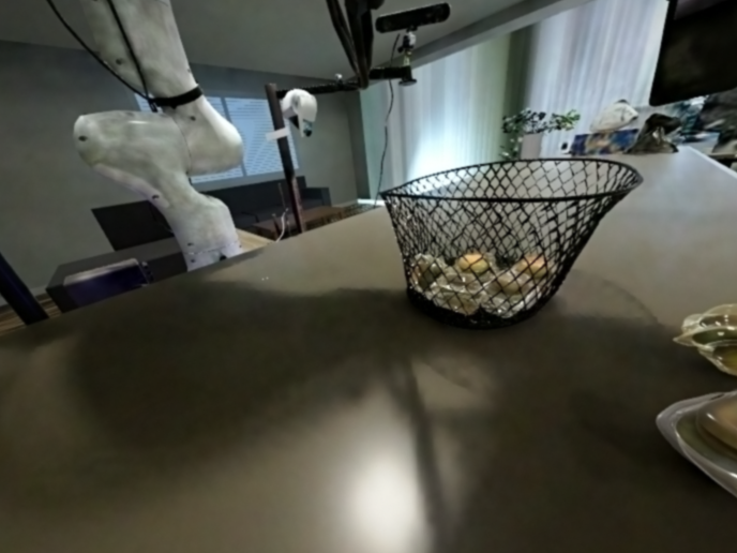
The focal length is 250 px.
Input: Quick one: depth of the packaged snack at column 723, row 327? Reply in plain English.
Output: The camera is 0.13 m from the packaged snack at column 723, row 327.
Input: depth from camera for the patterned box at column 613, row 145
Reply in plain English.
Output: Close to 1.17 m.
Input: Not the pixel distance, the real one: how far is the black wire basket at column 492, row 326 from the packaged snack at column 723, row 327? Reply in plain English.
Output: Around 0.11 m.
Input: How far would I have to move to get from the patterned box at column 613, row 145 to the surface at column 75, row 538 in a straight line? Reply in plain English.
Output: Straight line: 1.82 m.
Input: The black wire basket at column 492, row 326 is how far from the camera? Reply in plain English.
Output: About 0.20 m from the camera.
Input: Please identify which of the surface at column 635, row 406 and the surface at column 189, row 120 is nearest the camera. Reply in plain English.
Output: The surface at column 635, row 406 is closer.
